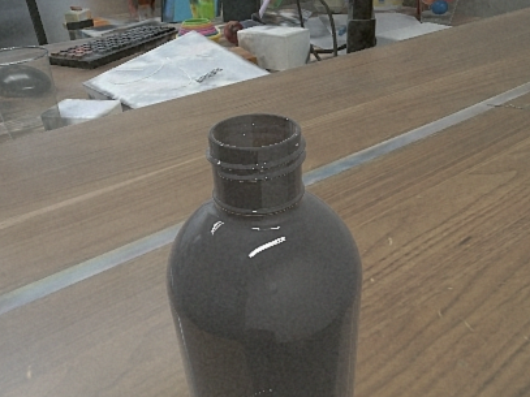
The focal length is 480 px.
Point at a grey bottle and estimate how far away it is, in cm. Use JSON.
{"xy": [244, 293], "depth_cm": 12.5}
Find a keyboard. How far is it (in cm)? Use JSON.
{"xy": [149, 38], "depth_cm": 106.7}
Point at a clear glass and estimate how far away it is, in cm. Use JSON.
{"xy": [436, 11], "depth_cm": 110.6}
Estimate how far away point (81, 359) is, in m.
0.25
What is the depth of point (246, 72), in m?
0.76
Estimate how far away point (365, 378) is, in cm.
23.1
